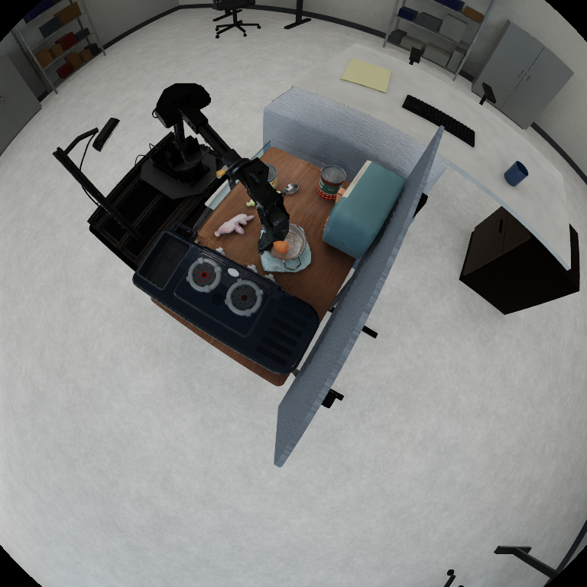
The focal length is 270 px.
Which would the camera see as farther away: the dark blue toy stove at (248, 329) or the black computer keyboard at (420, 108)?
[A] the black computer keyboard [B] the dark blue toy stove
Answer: A
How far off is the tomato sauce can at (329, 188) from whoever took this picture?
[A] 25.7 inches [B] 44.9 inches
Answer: A
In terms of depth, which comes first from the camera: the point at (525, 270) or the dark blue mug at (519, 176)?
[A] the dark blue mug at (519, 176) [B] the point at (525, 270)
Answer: A
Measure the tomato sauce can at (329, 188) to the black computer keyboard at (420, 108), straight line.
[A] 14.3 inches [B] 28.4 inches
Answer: B
